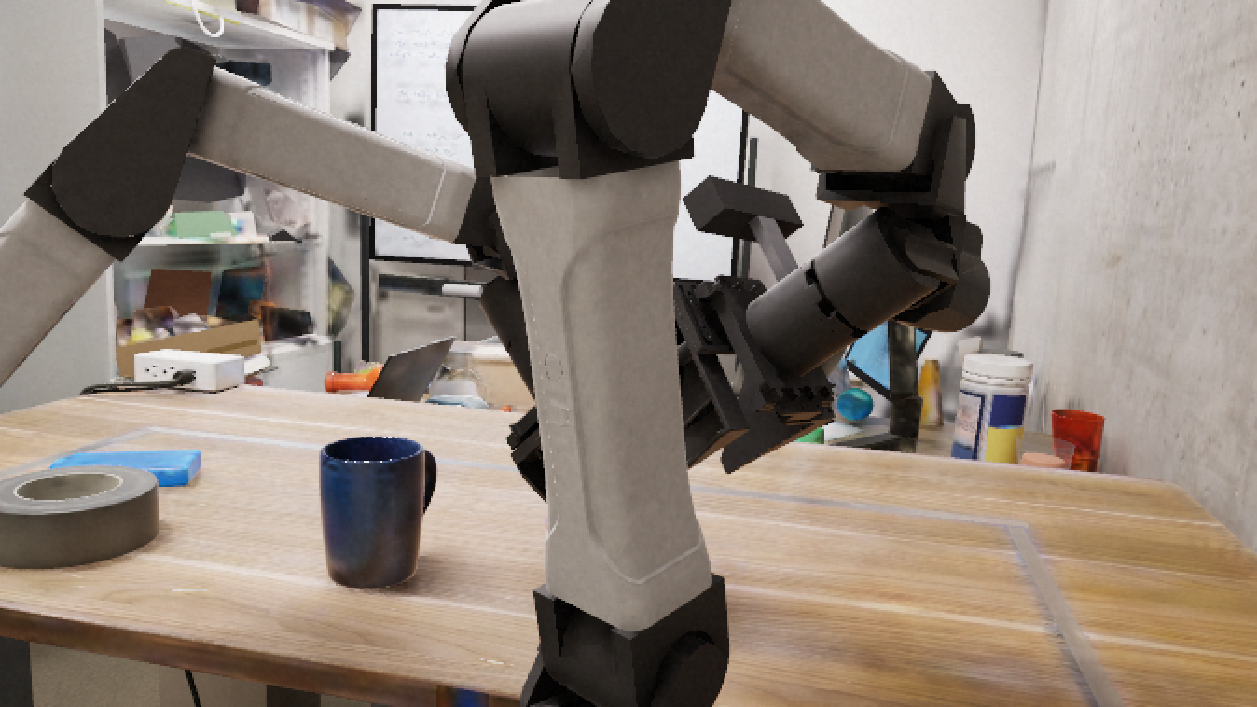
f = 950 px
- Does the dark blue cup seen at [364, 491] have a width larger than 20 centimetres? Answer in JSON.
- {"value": false}
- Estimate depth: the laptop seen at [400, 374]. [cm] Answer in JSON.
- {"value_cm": 164}
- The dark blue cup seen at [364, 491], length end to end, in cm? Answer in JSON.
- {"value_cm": 13}
